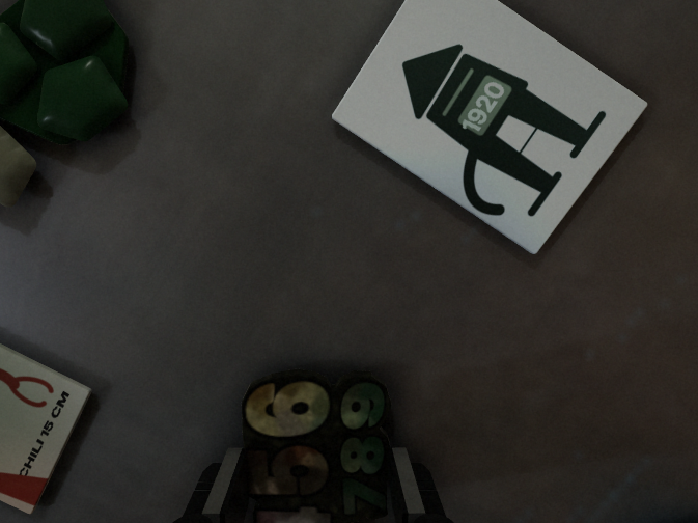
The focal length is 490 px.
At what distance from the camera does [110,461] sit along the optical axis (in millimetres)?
175

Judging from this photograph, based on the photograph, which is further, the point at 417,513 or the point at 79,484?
the point at 79,484

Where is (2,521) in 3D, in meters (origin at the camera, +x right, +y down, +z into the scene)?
(-0.131, 0.099, 0.178)

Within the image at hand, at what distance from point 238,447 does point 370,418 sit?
0.051 metres

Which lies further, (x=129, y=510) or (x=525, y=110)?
(x=129, y=510)

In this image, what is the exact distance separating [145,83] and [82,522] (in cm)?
16.2

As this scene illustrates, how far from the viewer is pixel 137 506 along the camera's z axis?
7.05 inches

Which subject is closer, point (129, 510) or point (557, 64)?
point (557, 64)

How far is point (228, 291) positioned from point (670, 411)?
163mm

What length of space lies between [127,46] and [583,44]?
5.55 inches

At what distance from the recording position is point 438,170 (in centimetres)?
15.7

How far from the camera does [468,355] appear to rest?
0.565ft

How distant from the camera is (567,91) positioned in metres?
0.154

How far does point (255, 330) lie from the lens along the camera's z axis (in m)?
0.168

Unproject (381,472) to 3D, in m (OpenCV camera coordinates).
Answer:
(0.011, 0.075, 0.172)

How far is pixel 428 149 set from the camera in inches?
6.13

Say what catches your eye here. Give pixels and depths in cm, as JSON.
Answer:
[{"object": "number magnet", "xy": [332, 439], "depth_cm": 16.9}, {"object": "green magnet", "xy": [11, 69], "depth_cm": 14.2}, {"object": "white flat rectangular block", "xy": [462, 53], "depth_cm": 15.1}]

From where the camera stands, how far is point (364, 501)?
0.571 ft
